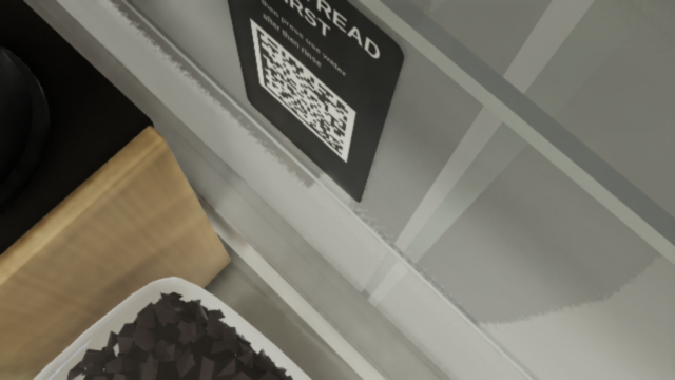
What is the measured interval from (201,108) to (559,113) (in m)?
0.189

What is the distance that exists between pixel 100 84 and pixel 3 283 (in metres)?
0.074

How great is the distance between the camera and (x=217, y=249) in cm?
34.1

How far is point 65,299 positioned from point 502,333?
0.536 ft

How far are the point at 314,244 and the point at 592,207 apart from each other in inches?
7.77

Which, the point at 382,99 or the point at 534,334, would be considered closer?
the point at 382,99

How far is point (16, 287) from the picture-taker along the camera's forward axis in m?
0.188

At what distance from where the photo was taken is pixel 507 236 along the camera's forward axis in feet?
0.384

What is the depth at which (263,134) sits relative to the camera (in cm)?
20.1

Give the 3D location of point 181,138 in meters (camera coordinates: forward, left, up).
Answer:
(0.301, 0.081, 0.027)

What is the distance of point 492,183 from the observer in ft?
0.347

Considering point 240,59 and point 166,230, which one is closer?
point 240,59

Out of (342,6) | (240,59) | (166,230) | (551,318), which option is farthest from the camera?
(166,230)

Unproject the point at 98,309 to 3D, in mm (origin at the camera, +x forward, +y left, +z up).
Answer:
(258, 107, -53)

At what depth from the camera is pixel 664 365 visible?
0.107m

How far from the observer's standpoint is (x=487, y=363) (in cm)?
20.0

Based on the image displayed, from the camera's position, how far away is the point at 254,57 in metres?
0.149

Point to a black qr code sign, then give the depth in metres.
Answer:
(310,75), 0.130 metres
